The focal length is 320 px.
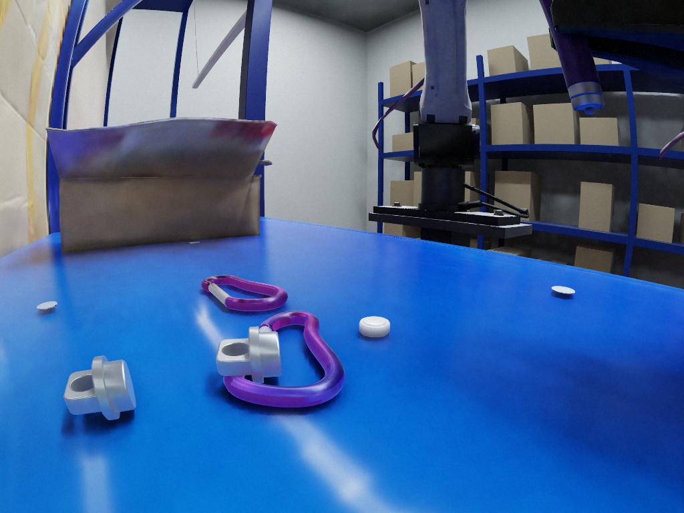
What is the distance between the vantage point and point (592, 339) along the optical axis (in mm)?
78

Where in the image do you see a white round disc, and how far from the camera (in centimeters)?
(376,324), 9.0 centimeters

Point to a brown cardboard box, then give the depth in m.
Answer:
(188, 191), 0.262 m

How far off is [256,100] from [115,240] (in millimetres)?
469

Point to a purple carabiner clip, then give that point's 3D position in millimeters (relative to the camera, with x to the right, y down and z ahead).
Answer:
(332, 362), at (-2, 23, 68)

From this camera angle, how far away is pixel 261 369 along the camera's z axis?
60 millimetres

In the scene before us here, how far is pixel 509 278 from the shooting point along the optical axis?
0.15 meters

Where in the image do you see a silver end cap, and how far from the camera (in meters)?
(102, 380), 0.042 meters

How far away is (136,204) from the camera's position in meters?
0.24

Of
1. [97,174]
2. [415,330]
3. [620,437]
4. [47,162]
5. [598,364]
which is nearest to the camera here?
[620,437]

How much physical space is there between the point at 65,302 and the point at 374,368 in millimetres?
133

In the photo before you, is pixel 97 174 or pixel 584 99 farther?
pixel 97 174

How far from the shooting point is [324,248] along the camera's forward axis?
9.47 inches

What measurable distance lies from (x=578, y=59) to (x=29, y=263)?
0.35 metres

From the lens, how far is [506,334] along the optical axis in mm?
89

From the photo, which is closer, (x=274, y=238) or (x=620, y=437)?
(x=620, y=437)

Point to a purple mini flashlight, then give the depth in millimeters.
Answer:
(571,57), 71 millimeters

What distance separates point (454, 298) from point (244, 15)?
1054 millimetres

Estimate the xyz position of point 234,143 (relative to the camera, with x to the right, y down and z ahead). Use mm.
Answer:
(-89, -93, 245)

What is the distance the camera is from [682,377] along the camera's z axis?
0.154ft

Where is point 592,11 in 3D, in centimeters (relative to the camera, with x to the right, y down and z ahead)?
(8.1, -7.9, 5.8)

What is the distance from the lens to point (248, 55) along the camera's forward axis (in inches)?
21.96
